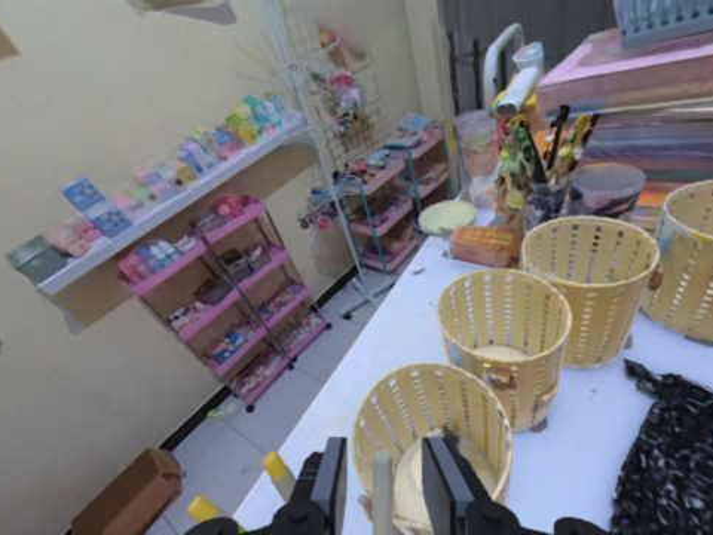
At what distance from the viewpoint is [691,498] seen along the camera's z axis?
0.18 m

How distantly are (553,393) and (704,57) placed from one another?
0.907ft

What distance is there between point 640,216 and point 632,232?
0.10 m

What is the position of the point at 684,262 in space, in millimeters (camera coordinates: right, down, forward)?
(246, -4, 221)

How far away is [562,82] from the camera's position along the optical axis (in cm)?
29.5

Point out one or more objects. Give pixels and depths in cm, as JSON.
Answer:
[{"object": "orange box", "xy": [493, 253], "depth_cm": 36.1}, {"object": "long thin stick", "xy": [383, 479], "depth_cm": 11.5}]

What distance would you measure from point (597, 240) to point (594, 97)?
144mm

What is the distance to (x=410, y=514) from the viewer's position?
21.9cm

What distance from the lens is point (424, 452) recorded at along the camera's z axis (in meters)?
0.11

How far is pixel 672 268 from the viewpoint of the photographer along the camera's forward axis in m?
0.23

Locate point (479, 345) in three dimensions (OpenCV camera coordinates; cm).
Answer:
(12.2, 7.5, 29.4)

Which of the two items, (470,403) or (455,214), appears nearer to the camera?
(470,403)

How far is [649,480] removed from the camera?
0.622 feet

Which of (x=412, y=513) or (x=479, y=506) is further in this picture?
(x=412, y=513)

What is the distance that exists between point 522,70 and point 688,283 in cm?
44.2

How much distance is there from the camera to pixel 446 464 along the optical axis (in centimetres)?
9.6

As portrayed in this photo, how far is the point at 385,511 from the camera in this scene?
4.61 inches

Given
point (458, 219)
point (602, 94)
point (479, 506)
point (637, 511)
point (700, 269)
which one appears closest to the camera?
point (479, 506)
